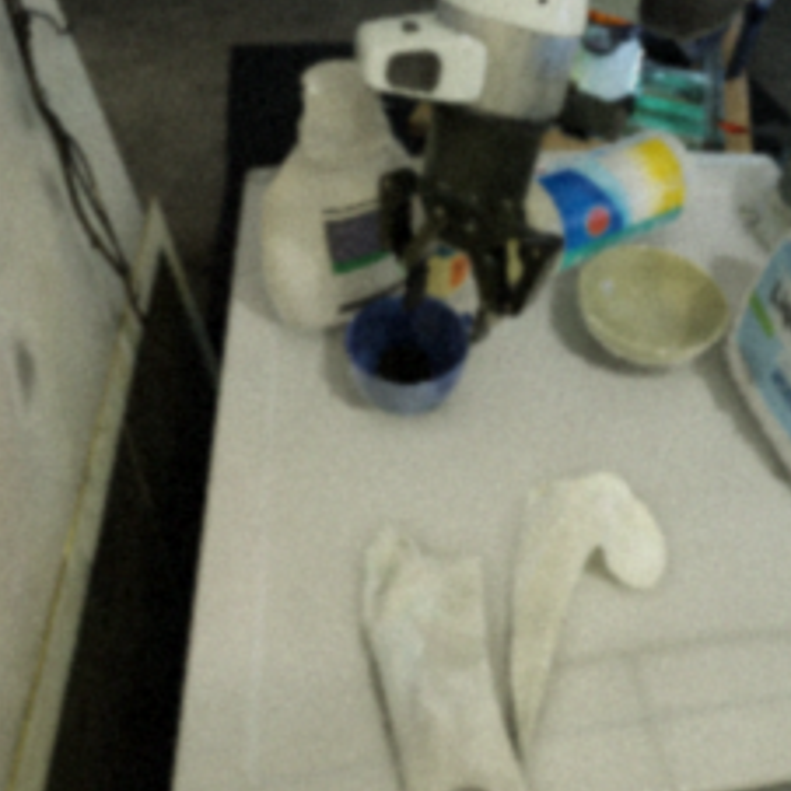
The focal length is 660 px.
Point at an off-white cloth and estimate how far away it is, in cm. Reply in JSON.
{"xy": [425, 610], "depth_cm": 44.3}
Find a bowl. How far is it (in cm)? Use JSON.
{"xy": [635, 323], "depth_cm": 66.2}
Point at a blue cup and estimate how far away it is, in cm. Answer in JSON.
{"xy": [362, 337], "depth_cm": 59.8}
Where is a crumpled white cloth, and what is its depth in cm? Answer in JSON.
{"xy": [565, 547], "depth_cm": 46.1}
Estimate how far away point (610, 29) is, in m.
1.095
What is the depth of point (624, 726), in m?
0.427
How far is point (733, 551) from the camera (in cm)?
51.3
